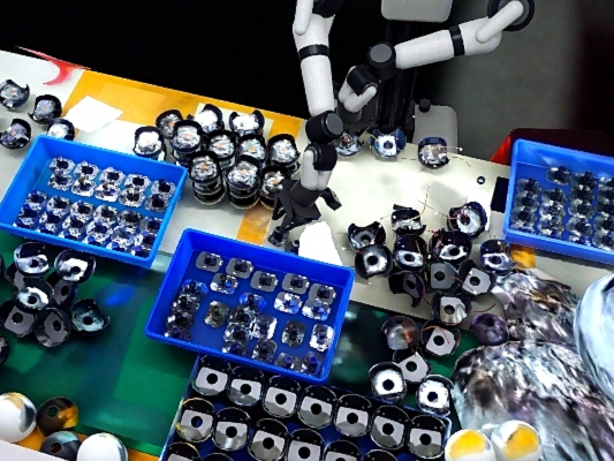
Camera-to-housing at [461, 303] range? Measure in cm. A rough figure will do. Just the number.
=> 167
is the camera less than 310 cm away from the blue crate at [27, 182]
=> Yes.
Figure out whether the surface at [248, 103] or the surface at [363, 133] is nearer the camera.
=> surface at [363, 133]
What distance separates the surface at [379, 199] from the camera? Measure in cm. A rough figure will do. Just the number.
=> 182
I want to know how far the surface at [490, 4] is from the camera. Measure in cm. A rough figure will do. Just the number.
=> 163
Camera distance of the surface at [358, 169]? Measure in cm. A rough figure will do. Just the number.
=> 186
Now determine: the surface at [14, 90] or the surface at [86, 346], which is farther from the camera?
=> surface at [14, 90]
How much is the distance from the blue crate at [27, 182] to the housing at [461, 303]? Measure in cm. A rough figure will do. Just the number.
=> 103
